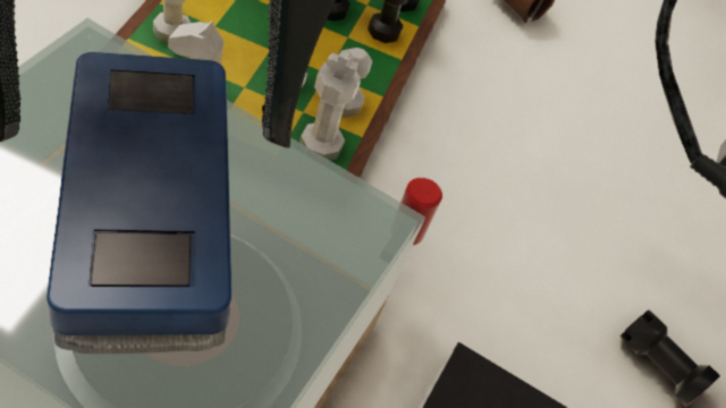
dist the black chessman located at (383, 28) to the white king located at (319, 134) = 106mm.
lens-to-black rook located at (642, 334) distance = 398mm.
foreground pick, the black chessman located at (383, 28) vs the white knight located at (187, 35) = The white knight.
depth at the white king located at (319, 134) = 420mm.
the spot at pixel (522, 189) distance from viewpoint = 462mm.
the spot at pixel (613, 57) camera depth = 554mm.
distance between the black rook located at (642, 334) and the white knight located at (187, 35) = 271mm.
